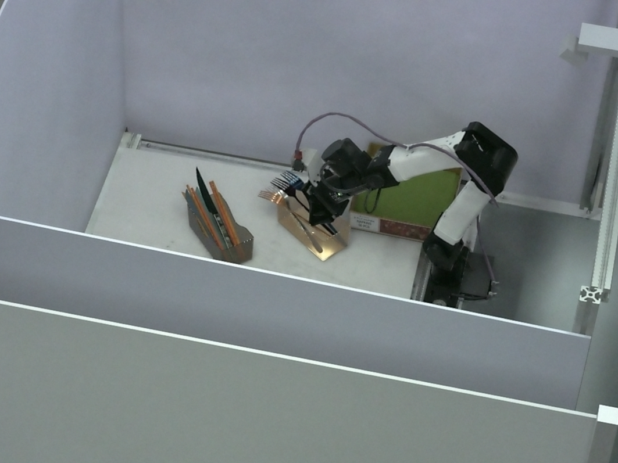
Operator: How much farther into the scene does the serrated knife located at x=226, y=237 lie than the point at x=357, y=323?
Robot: Looks like 4.1 feet.
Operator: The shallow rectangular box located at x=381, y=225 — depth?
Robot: About 14.4 feet from the camera.
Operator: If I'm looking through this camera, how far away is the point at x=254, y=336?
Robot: Maybe 10.4 feet.
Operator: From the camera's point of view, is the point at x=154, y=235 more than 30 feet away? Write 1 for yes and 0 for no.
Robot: 0
